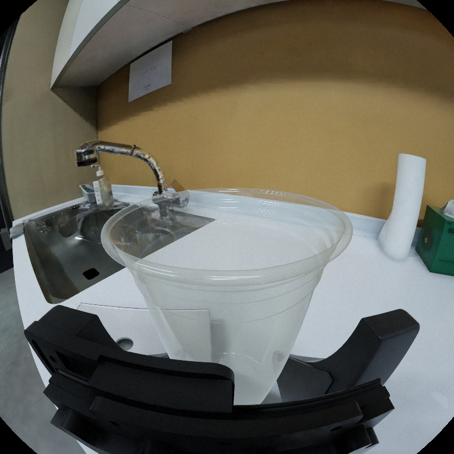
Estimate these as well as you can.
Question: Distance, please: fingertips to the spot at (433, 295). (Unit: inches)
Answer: That's about 14.1 in.

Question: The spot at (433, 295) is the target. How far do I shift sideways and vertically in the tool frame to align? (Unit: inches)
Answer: Move 13.8 in right and 1.4 in down.

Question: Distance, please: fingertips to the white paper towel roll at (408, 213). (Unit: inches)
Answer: That's about 15.9 in.

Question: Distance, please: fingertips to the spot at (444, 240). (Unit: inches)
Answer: That's about 17.3 in.

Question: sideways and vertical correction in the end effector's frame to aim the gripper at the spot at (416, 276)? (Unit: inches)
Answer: It's 14.0 in right and 1.1 in down in the gripper's frame.

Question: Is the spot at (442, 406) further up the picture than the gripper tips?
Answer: No.

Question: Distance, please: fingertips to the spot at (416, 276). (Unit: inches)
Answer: That's about 15.0 in.

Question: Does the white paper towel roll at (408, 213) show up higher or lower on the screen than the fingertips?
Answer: In the image, the white paper towel roll at (408, 213) appears higher than the fingertips.

